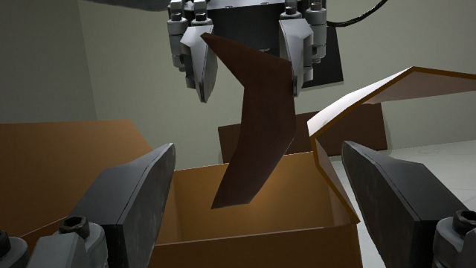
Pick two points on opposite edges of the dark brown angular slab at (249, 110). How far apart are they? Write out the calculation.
Physical span ≈ 5.5 cm
Opposite edges: (246, 45), (255, 195)
Span in the image = √((255 - 246)² + (195 - 45)²) = 150 px
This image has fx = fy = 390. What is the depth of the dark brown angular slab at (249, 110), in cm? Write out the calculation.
Depth = focal length × physical span / span in the image = 390 × 5.5 / 150 = 14.3 cm
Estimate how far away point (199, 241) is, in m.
0.364
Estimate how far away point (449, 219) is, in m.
0.075
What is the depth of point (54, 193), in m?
0.630
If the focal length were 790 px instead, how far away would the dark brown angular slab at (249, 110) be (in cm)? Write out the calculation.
Depth = focal length × physical span / span in the image = 790 × 5.5 / 150 = 29.0 cm
